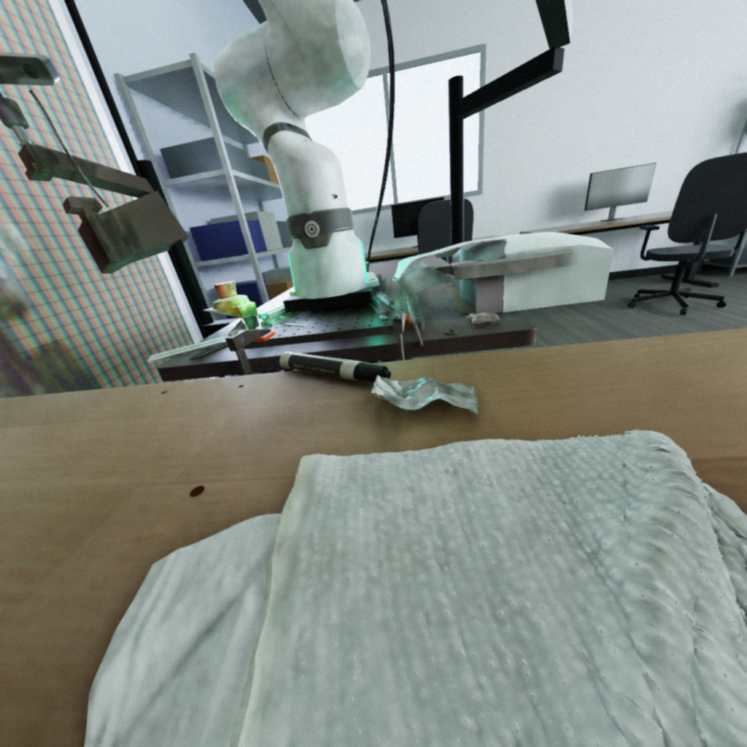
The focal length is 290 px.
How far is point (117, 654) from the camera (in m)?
0.089
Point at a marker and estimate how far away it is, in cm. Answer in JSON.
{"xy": [316, 361], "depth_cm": 26.5}
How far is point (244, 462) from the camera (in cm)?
17.6
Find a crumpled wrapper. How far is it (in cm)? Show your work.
Location: (387, 390)
Edge pixels: (372, 390), (476, 397)
Apparent span = √((476 - 372)² + (397 - 390)²) = 104 px
Real span ≈ 7.3 cm
Distance from the camera = focal length × real span / apparent span = 290 × 7.3 / 104 = 20.4 cm
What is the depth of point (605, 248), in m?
0.433
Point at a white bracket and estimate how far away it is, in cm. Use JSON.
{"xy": [181, 350], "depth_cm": 52.4}
